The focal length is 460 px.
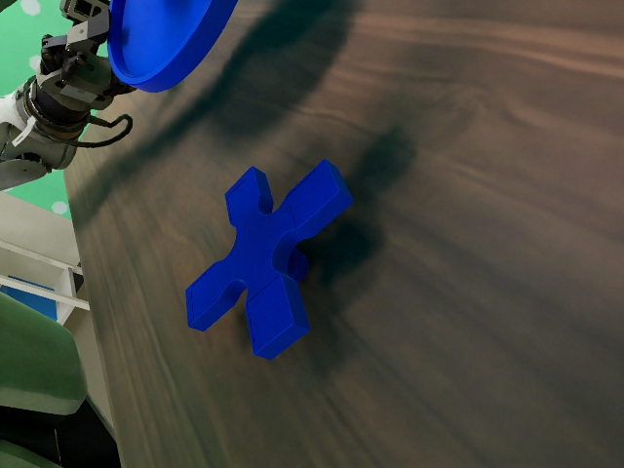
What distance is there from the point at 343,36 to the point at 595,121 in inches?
8.98

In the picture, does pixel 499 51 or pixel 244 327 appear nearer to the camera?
pixel 499 51

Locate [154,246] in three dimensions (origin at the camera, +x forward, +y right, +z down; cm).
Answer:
(46.3, -15.7, 1.2)

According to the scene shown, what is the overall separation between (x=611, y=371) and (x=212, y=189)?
34.2 cm

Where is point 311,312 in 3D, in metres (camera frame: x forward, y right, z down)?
(0.274, 0.000, 0.046)

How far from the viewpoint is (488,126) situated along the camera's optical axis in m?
0.24

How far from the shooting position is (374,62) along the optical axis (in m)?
0.33

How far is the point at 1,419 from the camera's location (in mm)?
426

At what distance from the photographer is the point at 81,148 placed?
85.5 cm

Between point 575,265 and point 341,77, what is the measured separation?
0.755ft

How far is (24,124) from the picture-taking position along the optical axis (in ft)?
1.74

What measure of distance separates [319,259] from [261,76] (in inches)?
9.48

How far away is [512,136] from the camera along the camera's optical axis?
0.23 metres

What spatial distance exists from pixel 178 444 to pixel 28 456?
216mm

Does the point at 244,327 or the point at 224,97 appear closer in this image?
the point at 244,327

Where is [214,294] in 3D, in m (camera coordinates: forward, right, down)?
(0.280, -0.059, 0.037)

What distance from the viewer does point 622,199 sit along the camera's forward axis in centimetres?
18.2

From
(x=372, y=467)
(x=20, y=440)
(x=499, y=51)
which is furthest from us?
(x=20, y=440)

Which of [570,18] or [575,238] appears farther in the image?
[570,18]

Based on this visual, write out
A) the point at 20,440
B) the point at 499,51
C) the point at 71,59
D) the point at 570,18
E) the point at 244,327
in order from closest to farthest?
the point at 570,18 < the point at 499,51 < the point at 244,327 < the point at 20,440 < the point at 71,59

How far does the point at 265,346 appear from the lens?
230mm

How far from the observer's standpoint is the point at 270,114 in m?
0.41

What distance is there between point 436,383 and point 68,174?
0.83 meters
